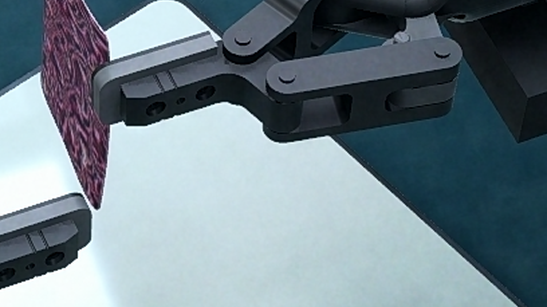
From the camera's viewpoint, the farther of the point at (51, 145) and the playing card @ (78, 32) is the point at (51, 145).
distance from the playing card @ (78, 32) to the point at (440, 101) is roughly 0.111 m
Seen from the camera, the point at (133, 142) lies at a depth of 1.024 m.
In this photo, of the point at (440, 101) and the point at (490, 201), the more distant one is the point at (490, 201).
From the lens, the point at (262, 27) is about 0.734 m away.
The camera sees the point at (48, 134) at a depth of 1.023 m.
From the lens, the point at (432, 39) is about 0.734 m away.
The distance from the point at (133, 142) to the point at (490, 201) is 0.150 m.
